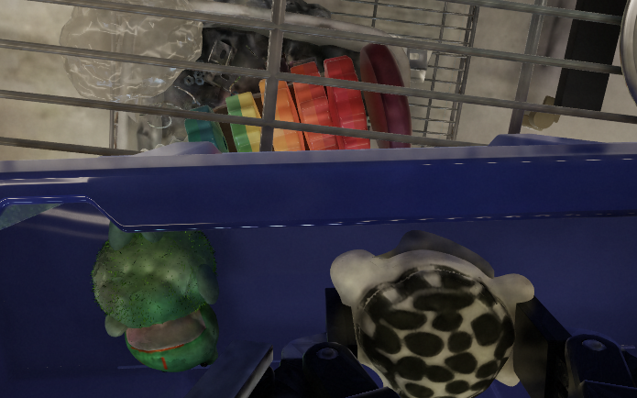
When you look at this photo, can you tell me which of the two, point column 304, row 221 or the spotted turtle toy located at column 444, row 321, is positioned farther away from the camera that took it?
The spotted turtle toy located at column 444, row 321
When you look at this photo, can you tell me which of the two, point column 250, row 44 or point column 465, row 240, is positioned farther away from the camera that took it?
Point column 250, row 44
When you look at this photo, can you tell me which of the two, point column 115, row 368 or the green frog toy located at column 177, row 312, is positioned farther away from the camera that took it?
Point column 115, row 368
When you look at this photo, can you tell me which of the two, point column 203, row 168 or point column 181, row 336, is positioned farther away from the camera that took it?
Point column 181, row 336
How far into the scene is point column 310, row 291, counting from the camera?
23.2 cm
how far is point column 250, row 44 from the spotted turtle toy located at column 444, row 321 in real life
65.8 cm
